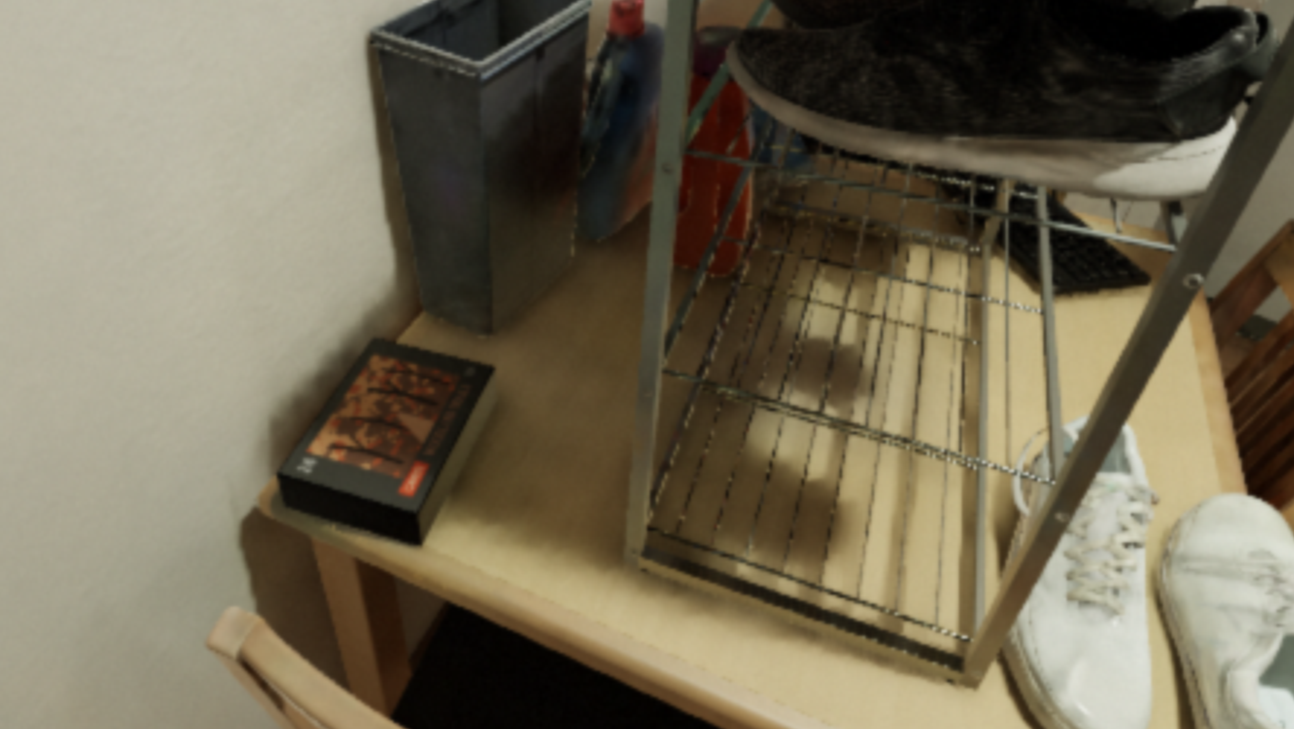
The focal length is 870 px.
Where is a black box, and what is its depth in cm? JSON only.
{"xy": [444, 400], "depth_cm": 87.5}
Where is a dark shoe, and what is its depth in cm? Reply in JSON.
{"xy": [1076, 62], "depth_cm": 46.3}
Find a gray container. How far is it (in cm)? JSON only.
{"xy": [523, 42], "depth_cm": 84.2}
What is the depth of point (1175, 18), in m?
0.50
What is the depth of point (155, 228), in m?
0.69
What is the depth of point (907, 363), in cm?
99.6
